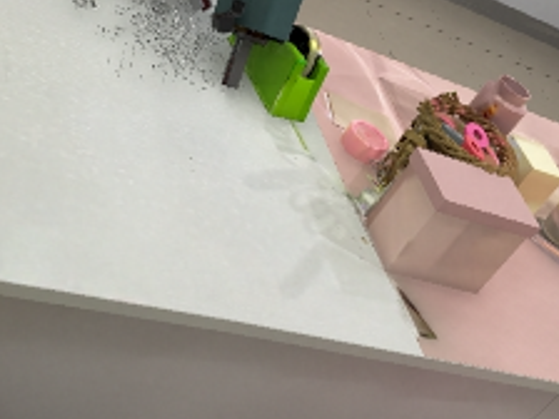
Depth estimate for the point at (x=275, y=320), please.
About 3.7 feet.

Depth estimate for the pink box at (x=422, y=255), please.
About 4.4 feet.

Depth estimate for the pink roll at (x=365, y=140), please.
About 4.9 feet.

